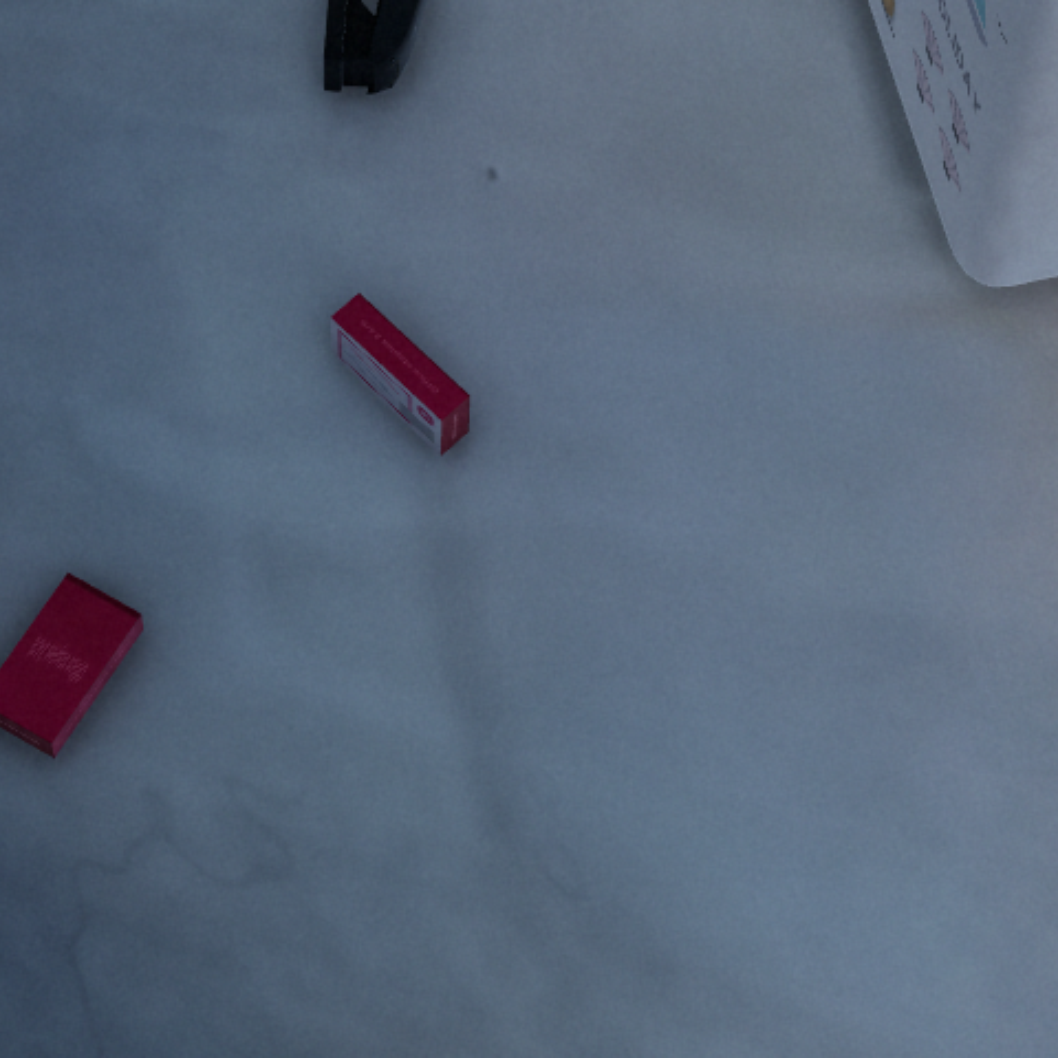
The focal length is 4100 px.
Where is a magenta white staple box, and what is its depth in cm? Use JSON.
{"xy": [402, 373], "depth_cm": 170.3}
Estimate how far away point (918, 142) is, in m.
1.78
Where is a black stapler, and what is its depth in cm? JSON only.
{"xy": [362, 51], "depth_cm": 177.2}
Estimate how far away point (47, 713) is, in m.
1.65
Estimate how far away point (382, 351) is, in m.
1.71
